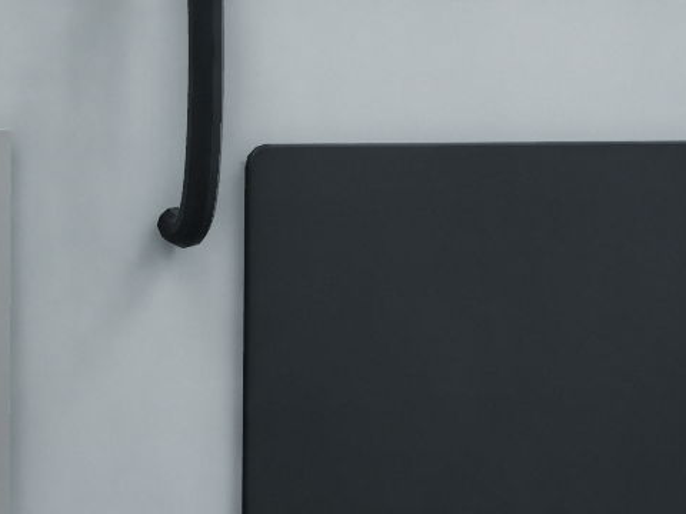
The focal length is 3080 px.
Operator: What distance is the spot at (493, 119) from the camera at? A rough figure will do. Answer in a sentence.
Robot: The distance from the camera to the spot at (493, 119) is 33 inches.
Operator: Is the spot at (9, 421) nearer than 45 inches to the camera or not? (yes/no)
Robot: Yes.
Operator: What distance separates the spot at (67, 4) from the spot at (9, 421)? A rough figure will do. Answer in a sentence.
Robot: The segment joining the spot at (67, 4) and the spot at (9, 421) has a length of 4 inches.
Operator: Need depth of the spot at (67, 4) from the camera. A rough figure will do. Answer in a sentence.
Robot: Looking through the camera, the spot at (67, 4) is about 30 inches away.
